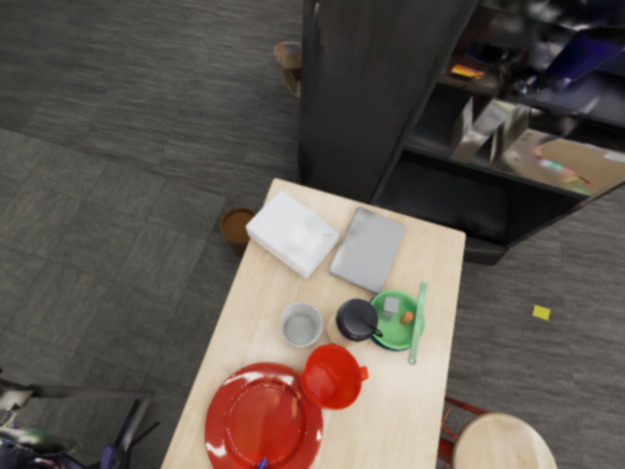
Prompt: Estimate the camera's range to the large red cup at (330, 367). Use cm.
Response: 84.7

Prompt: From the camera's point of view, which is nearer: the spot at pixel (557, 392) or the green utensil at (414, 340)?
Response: green utensil at (414, 340)

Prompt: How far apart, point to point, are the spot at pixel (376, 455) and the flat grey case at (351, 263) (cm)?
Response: 45.5

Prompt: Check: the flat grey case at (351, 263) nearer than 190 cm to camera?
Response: Yes

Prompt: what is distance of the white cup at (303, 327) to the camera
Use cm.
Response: 87.9

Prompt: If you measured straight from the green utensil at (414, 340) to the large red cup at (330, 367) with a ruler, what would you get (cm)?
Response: 21.5

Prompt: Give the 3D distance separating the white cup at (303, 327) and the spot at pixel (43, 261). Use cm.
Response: 172.3

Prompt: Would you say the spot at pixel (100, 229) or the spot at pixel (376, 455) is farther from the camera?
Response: spot at pixel (100, 229)

